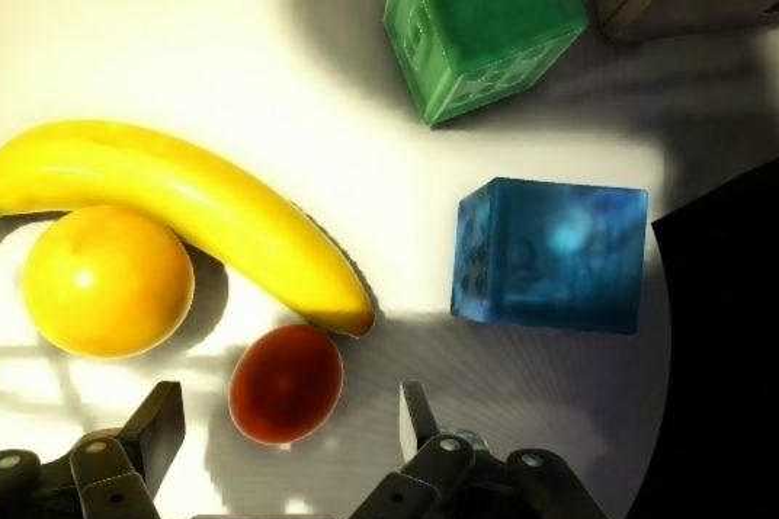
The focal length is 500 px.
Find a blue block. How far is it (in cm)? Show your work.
Location: (518, 228)
Edge pixels: (455, 247), (643, 263)
Apparent span = √((643 − 455)² + (263 − 247)²) = 189 px
Real span ≈ 7.4 cm
Distance = focal length × real span ÷ apparent span = 500 × 7.4 ÷ 189 = 19.6 cm
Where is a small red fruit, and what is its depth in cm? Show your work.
Location: (291, 391)
Edge pixels: (241, 430), (331, 340)
Apparent span = √((331 − 241)² + (430 − 340)²) = 127 px
Real span ≈ 5.1 cm
Distance = focal length × real span ÷ apparent span = 500 × 5.1 ÷ 127 = 20.1 cm
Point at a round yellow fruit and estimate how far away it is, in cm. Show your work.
Location: (124, 276)
Edge pixels: (108, 205), (108, 359)
Apparent span = 359 − 205 = 154 px
Real span ≈ 5.7 cm
Distance = focal length × real span ÷ apparent span = 500 × 5.7 ÷ 154 = 18.5 cm
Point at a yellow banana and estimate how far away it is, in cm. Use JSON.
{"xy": [124, 157], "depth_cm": 19.3}
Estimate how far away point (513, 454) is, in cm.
12.1
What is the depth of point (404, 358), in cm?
23.1
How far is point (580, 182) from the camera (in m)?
0.235
